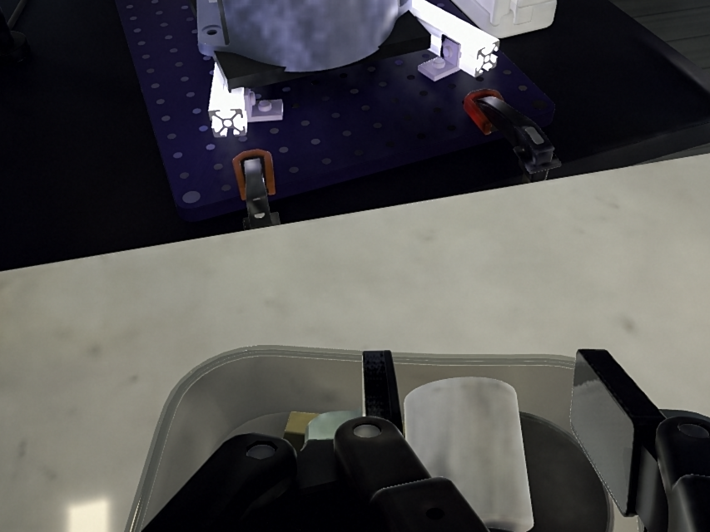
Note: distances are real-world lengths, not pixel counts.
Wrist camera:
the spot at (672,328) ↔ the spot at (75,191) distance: 0.414 meters
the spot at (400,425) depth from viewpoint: 0.130 meters
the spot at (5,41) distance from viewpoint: 0.622 meters
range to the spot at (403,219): 0.331 meters
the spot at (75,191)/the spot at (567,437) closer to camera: the spot at (567,437)
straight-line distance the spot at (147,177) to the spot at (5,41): 0.245 meters
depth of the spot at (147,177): 0.512 meters
